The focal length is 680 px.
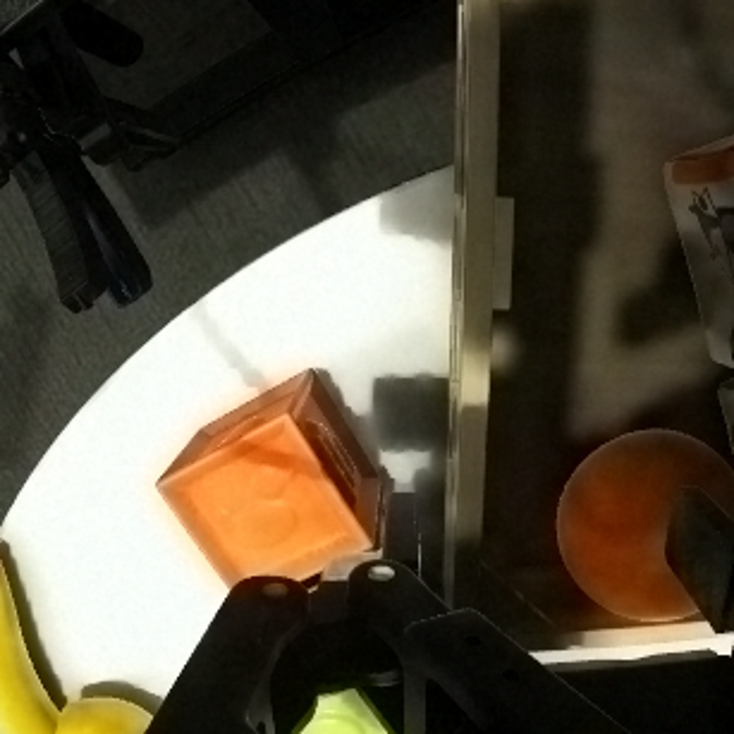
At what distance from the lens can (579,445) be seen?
0.25 meters

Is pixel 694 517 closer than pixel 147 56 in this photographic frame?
Yes

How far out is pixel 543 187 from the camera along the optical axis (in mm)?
231

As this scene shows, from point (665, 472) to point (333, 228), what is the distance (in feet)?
0.47

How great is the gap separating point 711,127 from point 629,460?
0.421ft

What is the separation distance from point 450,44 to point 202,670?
956 millimetres

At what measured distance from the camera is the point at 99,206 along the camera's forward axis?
29.3 cm

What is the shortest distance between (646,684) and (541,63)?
0.676 ft

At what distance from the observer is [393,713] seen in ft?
0.36

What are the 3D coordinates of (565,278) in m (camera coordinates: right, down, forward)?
(0.071, -0.032, 0.239)

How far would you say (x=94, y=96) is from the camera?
27.0cm

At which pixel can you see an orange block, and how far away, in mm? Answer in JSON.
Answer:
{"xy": [276, 481], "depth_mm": 215}

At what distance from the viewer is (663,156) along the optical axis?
0.23 metres

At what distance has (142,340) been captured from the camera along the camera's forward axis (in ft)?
3.36

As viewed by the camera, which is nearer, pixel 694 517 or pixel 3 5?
pixel 694 517

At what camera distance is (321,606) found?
11.6 cm

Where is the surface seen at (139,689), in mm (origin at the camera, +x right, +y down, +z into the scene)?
(-117, 159, 304)
